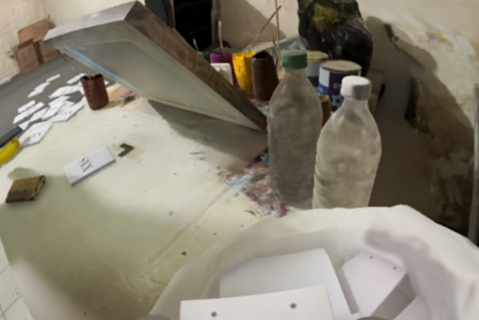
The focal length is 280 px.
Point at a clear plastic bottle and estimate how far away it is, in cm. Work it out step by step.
Location: (341, 168)
Opposite edges: (316, 152), (379, 157)
Size in the image = √((379 - 316)² + (157 - 152)²) = 63 px
Physical size ≈ 7.0 cm
Depth = focal length × physical size / size in the image = 280 × 7.0 / 63 = 31.1 cm
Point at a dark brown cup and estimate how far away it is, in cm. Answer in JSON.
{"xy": [261, 84], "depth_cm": 66.7}
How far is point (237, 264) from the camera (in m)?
0.242
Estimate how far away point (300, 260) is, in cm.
25.1
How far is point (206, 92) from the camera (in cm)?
41.7
